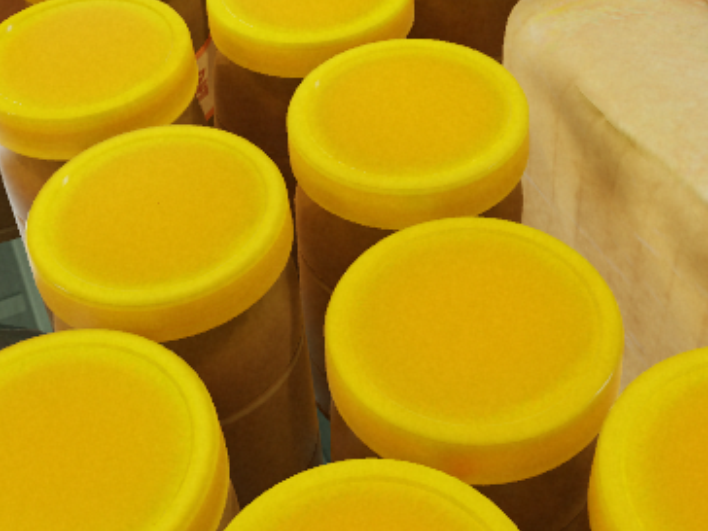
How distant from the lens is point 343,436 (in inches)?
9.00

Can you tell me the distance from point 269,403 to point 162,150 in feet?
0.211

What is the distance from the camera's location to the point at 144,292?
22.7cm

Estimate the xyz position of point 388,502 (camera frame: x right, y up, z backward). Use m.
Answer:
(0.006, -0.039, -0.190)

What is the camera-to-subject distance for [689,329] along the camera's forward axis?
27.1 centimetres

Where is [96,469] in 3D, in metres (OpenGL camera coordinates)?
(-0.045, -0.035, -0.198)

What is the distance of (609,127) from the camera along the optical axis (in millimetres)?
280

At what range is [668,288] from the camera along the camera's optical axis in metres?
0.274

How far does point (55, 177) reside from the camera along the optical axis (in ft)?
0.830

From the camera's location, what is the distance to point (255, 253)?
23.3 centimetres

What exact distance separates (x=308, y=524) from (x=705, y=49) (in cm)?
17.6

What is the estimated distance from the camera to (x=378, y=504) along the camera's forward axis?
7.47 inches

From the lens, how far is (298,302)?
0.264m

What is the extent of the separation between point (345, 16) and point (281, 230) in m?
0.080

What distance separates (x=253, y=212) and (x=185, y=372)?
4.5 centimetres

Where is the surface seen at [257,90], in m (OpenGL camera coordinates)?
(-0.027, 0.049, -0.303)

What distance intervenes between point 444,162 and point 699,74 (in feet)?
0.272
